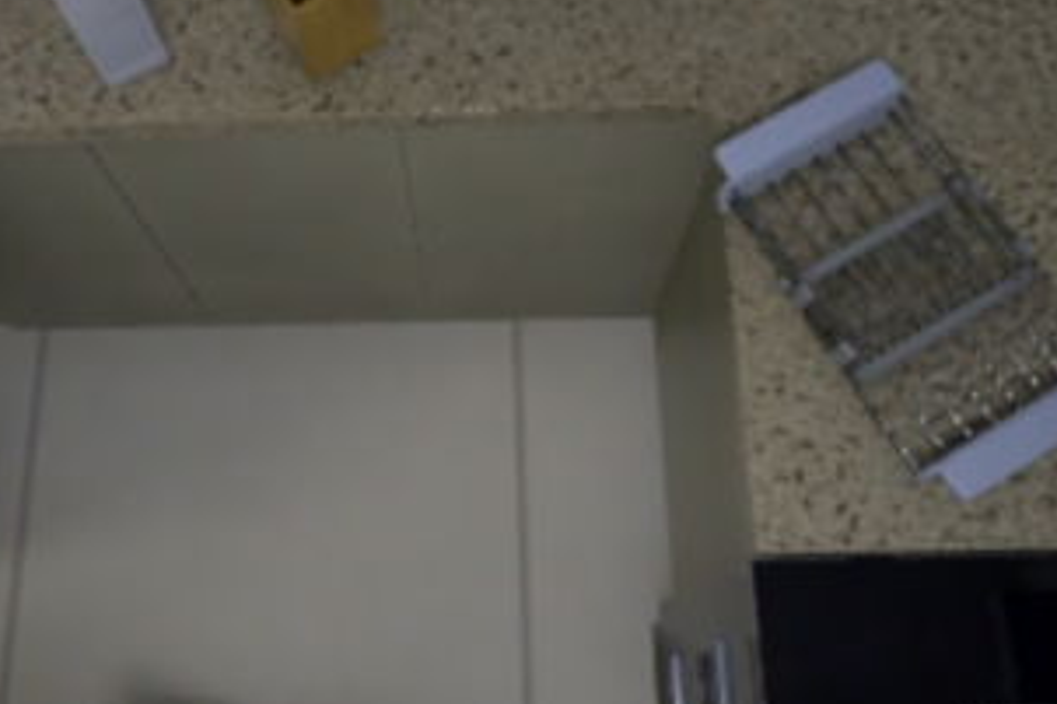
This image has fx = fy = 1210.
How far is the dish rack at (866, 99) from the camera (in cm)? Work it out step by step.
Real size ≈ 38.3 cm
Edges: (795, 105), (1042, 455)
Size in the image = sqrt((1042 - 795)^2 + (455 - 105)^2) = 428 px
Distance = focal length * real size / size in the image = 1210 * 38.3 / 428 = 108.3 cm
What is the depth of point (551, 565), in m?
1.91
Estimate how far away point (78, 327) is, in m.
2.05
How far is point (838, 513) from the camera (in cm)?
111.2
